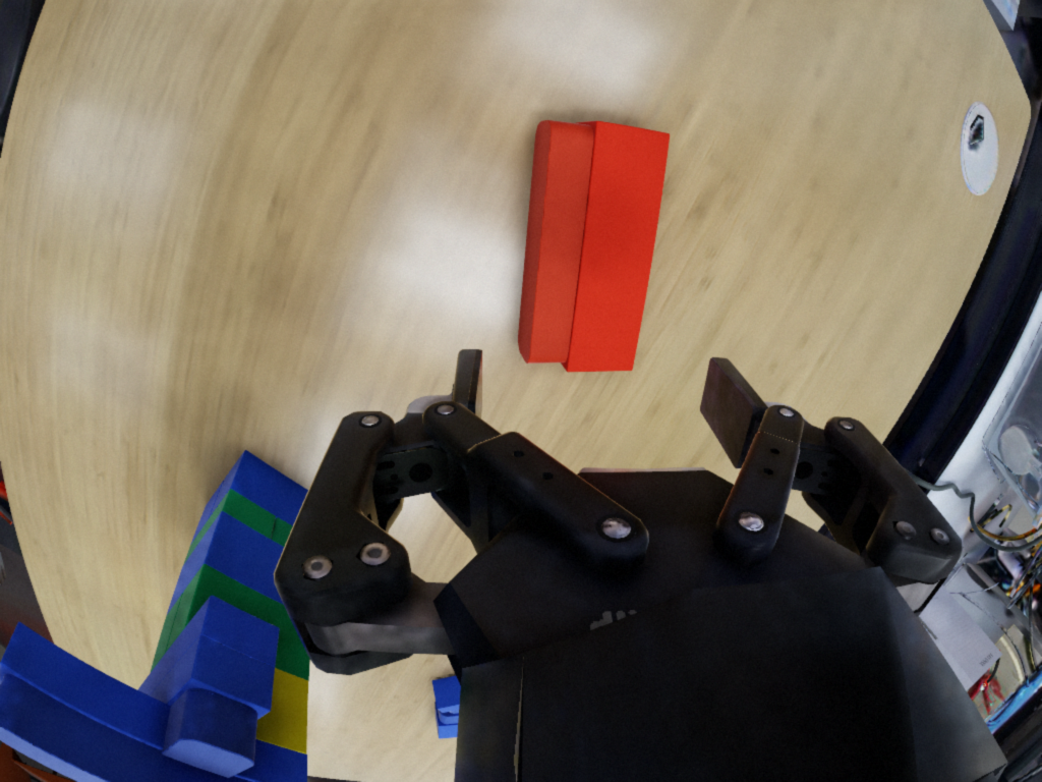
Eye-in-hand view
If you measured straight from the blue building block at 223,741 to the white disc at 984,170 with a ruler, what would you get? Measure in centimetres. Round it. Number only.

66

To pick up the red building block at 568,267, how wide is it across? Measure in centimetres. Round it. Number only.

6

Which of the red building block at 568,267 and the white disc at 984,170 is at the greater distance from the camera?

white disc

Need the closer of the blue building block at 223,741 and the blue block at 289,494 to the camera.

blue building block

